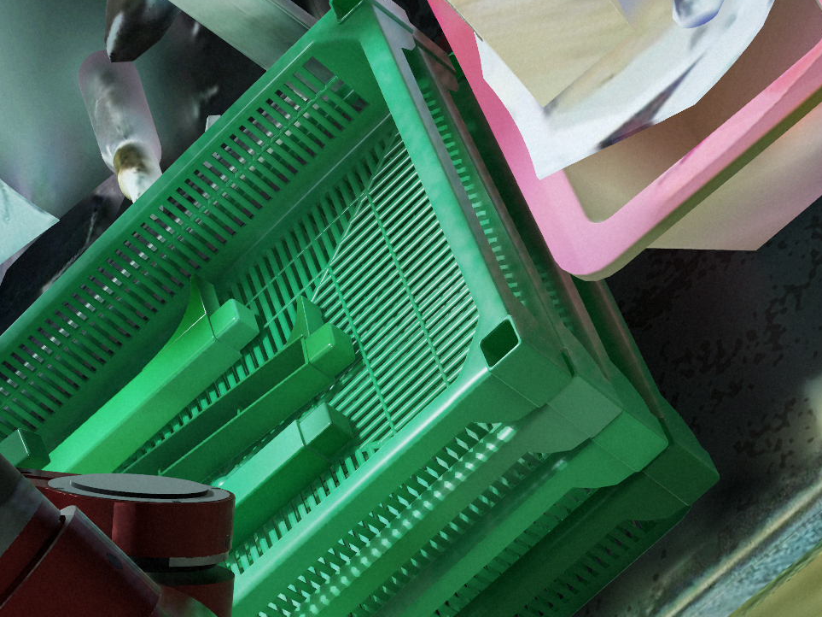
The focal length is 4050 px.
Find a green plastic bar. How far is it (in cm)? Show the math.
Pixel: (321, 439)
Edges: (258, 452), (296, 496)
Apparent span = sqrt((296 - 258)^2 + (496 - 452)^2) = 58 px
True span ≈ 2.8 cm
Depth = focal length * true span / apparent span = 4050 * 2.8 / 58 = 195.5 cm
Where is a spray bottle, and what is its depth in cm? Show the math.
Pixel: (107, 84)
Edges: (94, 134), (151, 115)
Apparent span = sqrt((151 - 94)^2 + (134 - 115)^2) = 60 px
True span ≈ 3.2 cm
Depth = focal length * true span / apparent span = 4050 * 3.2 / 60 = 216.0 cm
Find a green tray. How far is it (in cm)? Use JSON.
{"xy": [502, 384], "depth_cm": 182.5}
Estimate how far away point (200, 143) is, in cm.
205.2
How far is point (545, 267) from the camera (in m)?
1.95
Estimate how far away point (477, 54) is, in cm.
203.9
